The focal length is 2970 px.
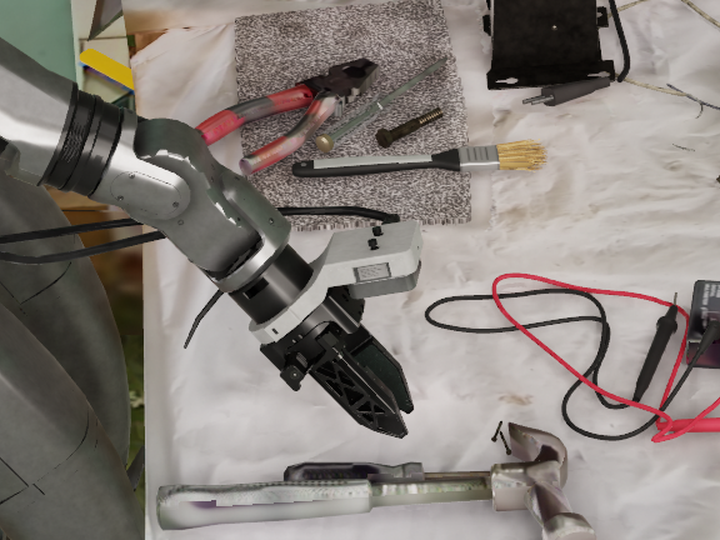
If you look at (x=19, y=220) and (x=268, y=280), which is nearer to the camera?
(x=268, y=280)

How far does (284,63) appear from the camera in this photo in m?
2.336

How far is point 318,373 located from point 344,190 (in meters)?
0.363

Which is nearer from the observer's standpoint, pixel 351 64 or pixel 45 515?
pixel 45 515

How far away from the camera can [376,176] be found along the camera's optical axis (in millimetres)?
2193

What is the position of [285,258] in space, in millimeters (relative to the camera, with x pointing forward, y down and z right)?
(1833, -7, -46)

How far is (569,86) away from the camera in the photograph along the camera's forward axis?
89.00 inches

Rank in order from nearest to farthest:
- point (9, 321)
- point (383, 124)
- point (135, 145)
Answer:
point (135, 145)
point (9, 321)
point (383, 124)

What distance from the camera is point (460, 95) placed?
2.282 metres

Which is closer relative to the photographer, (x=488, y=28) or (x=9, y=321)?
(x=9, y=321)

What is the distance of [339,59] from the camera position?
2.337 meters

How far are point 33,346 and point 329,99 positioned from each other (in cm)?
31.3

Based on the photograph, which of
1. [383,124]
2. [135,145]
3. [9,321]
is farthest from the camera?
[383,124]

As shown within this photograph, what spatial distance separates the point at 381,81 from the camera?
2.305 meters

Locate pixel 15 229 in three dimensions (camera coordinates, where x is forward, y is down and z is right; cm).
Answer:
(228.2, -3.1, -26.4)

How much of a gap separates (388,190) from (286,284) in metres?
0.360

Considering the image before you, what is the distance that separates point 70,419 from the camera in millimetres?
2113

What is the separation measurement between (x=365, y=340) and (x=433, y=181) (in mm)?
322

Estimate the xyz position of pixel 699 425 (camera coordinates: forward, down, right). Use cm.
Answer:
(192.2, 10.1, 21.9)

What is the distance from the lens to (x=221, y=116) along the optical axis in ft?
7.356

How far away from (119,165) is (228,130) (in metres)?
0.459

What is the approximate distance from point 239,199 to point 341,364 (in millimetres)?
121

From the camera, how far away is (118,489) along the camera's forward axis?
2149mm
